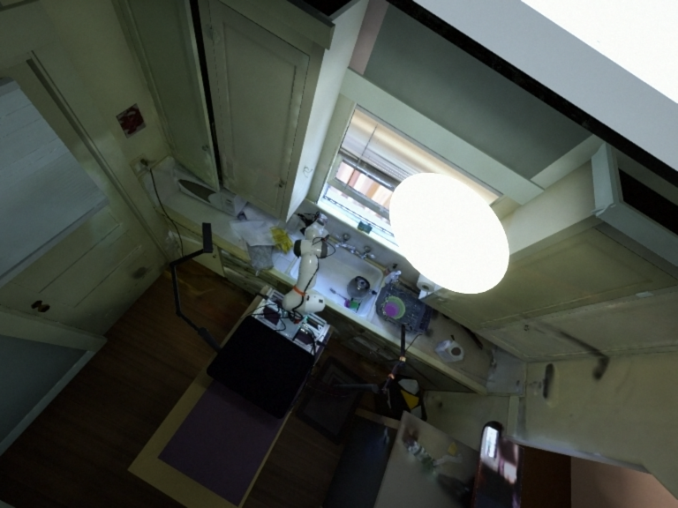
I need to know if point (x=204, y=316) is closer than 3 feet to the camera. Answer yes or no.
Answer:
No
which of point (x=261, y=447) and the grey oven mitt at (x=257, y=261) does the camera see from farther away
Answer:
grey oven mitt at (x=257, y=261)
How far from the window blinds at (x=369, y=150) is the grey oven mitt at (x=257, y=261) in feet? Just the number.
Answer:
3.7
what is distance of the cabinet door at (x=531, y=336) to the camera
Use feet. Just the number.
Answer:
5.5
